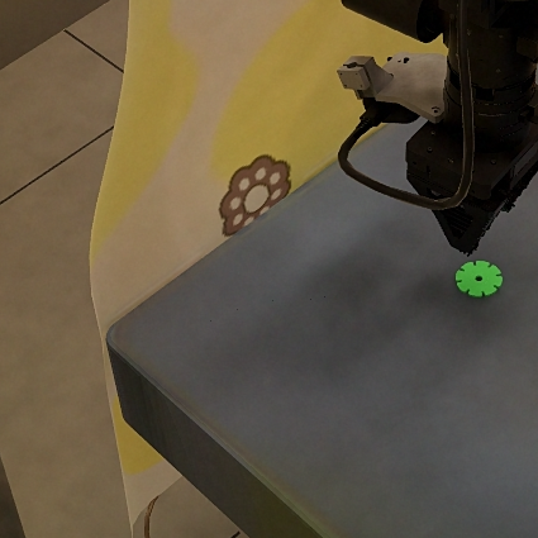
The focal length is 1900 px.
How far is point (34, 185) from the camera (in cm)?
247.7
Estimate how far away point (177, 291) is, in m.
1.359
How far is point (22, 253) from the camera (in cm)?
239.9
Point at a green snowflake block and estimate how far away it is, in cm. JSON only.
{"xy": [476, 271], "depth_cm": 136.2}
